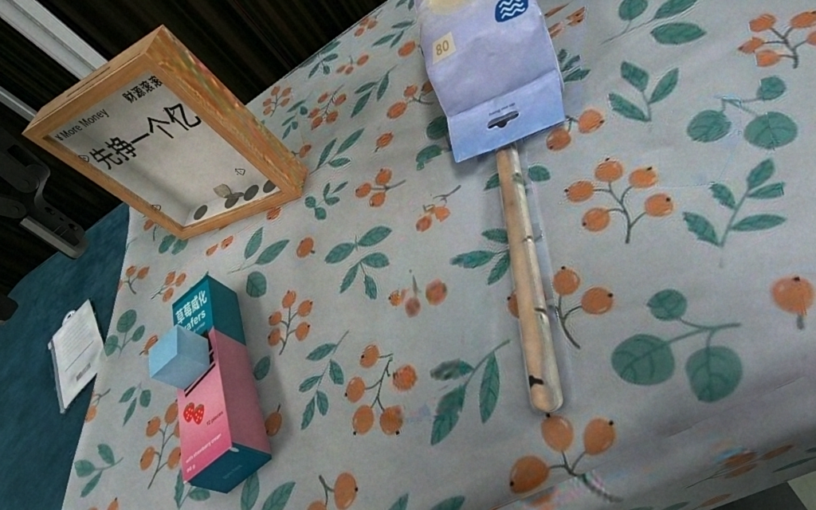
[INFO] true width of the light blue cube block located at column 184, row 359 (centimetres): 5.4
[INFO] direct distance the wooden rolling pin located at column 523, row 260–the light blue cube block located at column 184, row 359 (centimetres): 29.5
